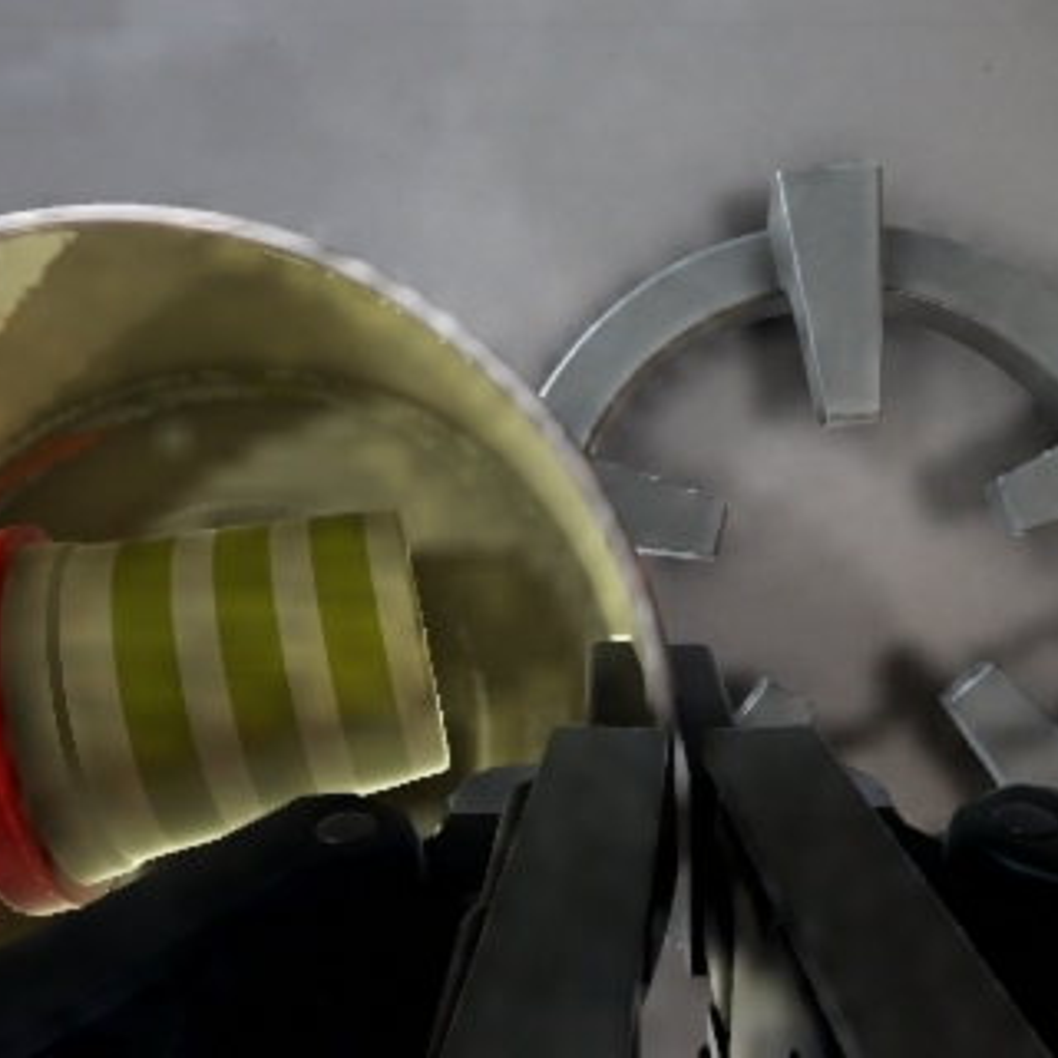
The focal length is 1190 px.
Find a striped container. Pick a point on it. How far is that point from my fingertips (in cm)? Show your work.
Where the fingertips would meet: pixel (649, 716), depth ~ 14.7 cm
Striped container: pixel (309, 679), depth ~ 14.4 cm
Ahead = object depth - fingertip depth = 14.4 - 14.7 = -0.3 cm
Right of the fingertips ~ -4.1 cm
Down from the fingertips ~ -0.5 cm
Straight-line distance = sqrt(ahead**2 + right**2 + down**2) = sqrt((-0.3)**2 + (-4.1)**2 + (-0.5)**2) = 4.1 cm
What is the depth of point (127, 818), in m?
0.144
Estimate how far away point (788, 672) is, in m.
0.225
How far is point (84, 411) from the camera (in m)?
0.184
